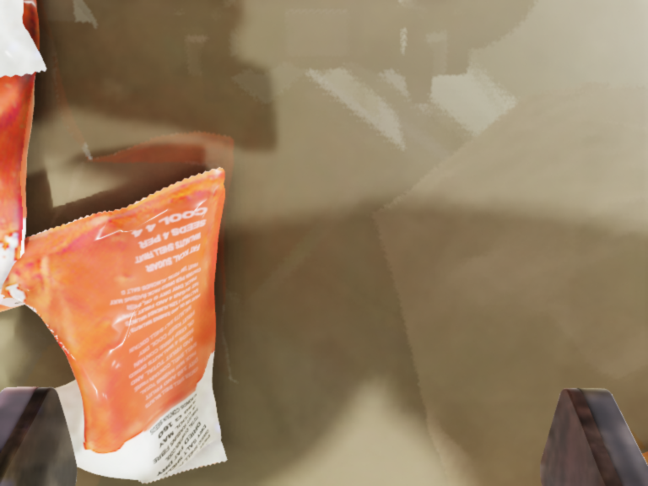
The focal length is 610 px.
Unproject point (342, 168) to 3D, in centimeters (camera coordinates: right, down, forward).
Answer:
(0.5, -2.0, 16.6)

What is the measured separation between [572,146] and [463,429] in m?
0.116

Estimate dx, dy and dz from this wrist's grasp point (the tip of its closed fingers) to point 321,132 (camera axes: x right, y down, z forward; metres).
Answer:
(0.002, -0.054, 0.055)

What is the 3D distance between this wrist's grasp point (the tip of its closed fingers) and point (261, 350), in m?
0.100

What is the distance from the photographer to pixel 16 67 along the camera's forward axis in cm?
12.8

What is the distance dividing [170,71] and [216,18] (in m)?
0.018

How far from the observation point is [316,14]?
0.472ft

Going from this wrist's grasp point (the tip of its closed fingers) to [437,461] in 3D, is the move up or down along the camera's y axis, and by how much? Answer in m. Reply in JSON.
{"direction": "down", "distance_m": 0.060}

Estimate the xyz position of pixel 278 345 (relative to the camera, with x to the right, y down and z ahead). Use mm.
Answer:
(-15, 34, 202)

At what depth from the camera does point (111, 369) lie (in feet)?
0.502

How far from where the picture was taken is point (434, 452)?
23.3cm

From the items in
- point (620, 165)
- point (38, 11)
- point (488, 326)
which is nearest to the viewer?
point (38, 11)

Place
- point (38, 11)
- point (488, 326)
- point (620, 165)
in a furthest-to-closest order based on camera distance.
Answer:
1. point (488, 326)
2. point (620, 165)
3. point (38, 11)

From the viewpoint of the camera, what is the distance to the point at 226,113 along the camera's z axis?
0.157 m

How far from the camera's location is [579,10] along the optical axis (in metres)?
0.143

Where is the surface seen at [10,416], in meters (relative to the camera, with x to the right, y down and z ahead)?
(-0.044, 0.024, 0.085)

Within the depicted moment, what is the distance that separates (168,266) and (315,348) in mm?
67

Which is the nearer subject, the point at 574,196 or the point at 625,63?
the point at 625,63

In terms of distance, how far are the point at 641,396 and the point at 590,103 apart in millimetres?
118

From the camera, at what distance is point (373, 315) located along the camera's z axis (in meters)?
0.195

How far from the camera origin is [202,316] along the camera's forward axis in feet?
0.574

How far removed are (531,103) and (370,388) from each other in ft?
0.364

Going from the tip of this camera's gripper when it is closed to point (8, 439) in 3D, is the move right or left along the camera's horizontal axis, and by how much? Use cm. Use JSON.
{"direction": "left", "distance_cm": 4.0}

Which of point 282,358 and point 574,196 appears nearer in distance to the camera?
point 574,196

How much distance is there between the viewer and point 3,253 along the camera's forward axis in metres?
0.146

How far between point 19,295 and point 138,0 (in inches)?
2.97

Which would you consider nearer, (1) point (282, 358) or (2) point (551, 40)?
(2) point (551, 40)
